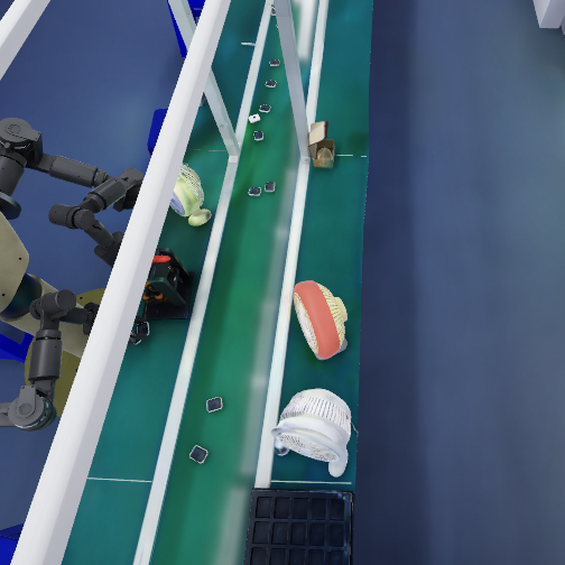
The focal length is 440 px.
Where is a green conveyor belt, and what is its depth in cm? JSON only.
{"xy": [258, 237], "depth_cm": 171.3}
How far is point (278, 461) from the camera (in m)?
1.334
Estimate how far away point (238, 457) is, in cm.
134.0
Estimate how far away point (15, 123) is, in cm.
128.1
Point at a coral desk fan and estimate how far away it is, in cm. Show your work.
Position in the image: (316, 302)
Edge pixels: (308, 281), (337, 353)
Size in pixels = sqrt((337 - 308)^2 + (353 - 281)^2) = 78 px
Physical size: about 23.3 cm
Distance from the camera = focal length * physical size / size in pixels = 440 * 23.3 / 78 = 131.4 cm
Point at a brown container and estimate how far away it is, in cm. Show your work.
Position in the image: (325, 149)
Edge pixels: (321, 122), (321, 168)
Size in pixels = 168 - 122 = 46 px
Physical size: about 18.5 cm
Distance from the camera = focal length * physical size / size in pixels = 440 * 18.5 / 46 = 177.0 cm
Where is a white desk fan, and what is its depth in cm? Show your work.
Position in the image: (304, 429)
Edge pixels: (281, 414), (349, 440)
Size in pixels = sqrt((349 - 281)^2 + (440 - 414)^2) = 73 px
Physical size: about 20.2 cm
Distance from the camera = focal length * physical size / size in pixels = 440 * 20.2 / 73 = 121.8 cm
